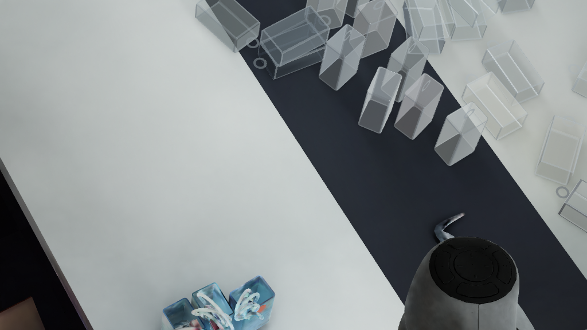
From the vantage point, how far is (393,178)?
5.220 ft

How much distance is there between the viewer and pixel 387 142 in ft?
5.302

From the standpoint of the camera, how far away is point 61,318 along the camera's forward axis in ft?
7.086

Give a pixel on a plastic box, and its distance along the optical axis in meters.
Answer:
(567, 140), 1.611 meters

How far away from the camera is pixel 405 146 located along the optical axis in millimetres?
1616

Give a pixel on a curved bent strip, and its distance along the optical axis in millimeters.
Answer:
(437, 228), 1551 millimeters

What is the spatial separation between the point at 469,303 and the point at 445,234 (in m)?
0.522

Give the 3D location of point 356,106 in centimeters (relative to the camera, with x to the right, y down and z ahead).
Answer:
(7.8, -7.1, 163.7)

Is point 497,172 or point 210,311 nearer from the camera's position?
point 210,311

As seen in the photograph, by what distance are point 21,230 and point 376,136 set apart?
2.755 ft

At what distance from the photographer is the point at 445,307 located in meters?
1.040

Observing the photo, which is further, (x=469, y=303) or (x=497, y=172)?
(x=497, y=172)

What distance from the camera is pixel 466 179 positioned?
1.602 metres

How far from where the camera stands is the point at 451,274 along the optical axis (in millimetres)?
1043

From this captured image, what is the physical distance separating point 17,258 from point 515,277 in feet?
4.324

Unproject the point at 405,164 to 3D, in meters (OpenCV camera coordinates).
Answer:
(0.135, 0.000, 1.603)

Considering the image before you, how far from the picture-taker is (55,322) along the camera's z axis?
2.155m

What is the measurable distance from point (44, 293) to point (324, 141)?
0.762 m

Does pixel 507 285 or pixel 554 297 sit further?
pixel 554 297

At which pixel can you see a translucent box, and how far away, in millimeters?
(335, 62), 1606 millimeters
